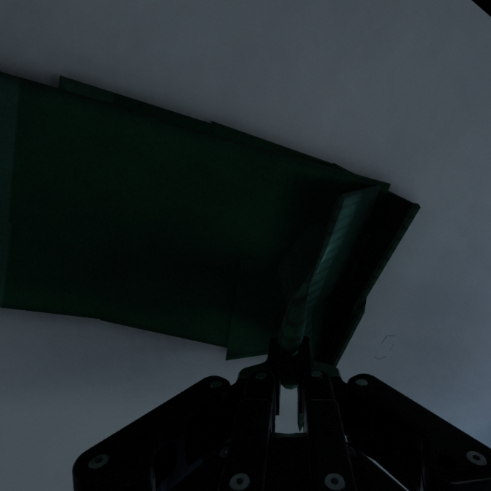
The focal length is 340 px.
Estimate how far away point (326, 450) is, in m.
0.10
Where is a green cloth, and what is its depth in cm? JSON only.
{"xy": [89, 156], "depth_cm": 18.0}
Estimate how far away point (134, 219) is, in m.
0.20
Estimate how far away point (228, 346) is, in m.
0.26
